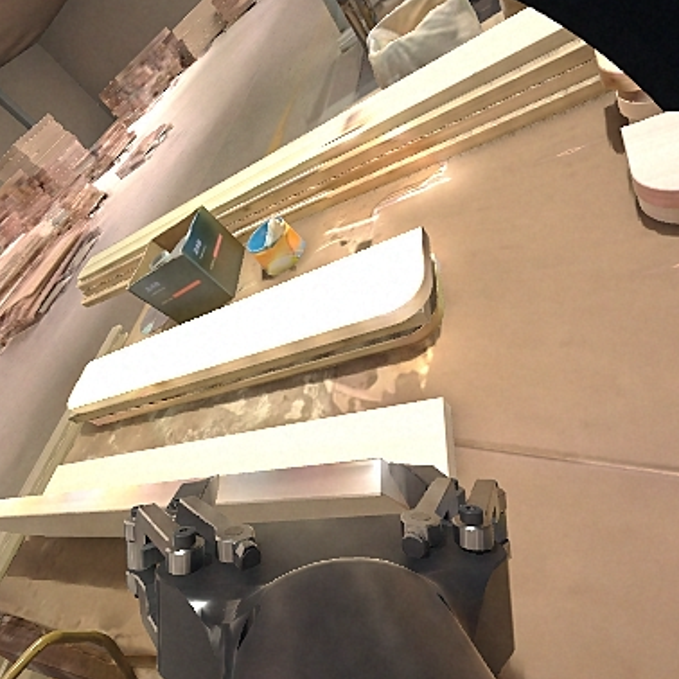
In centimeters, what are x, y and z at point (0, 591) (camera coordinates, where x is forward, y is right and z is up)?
(54.9, -47.5, -34.7)

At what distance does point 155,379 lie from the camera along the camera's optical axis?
53.1 centimetres

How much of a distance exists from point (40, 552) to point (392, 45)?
34.66 inches

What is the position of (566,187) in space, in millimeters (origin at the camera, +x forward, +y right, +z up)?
(430, 211, 149)

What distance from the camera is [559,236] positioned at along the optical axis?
0.40 meters

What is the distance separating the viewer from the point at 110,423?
0.65 meters

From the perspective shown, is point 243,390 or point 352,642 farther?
point 243,390

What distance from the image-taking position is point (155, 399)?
0.57 m

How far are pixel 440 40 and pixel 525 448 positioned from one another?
0.58 metres

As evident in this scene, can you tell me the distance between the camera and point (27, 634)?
1.655 feet

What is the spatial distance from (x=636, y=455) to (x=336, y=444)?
0.664ft

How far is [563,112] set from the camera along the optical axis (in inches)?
19.48

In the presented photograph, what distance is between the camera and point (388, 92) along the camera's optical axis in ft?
1.97

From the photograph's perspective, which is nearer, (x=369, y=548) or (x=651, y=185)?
(x=369, y=548)

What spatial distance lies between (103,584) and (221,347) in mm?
291

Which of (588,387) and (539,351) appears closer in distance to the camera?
(588,387)

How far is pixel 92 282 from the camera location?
1030mm
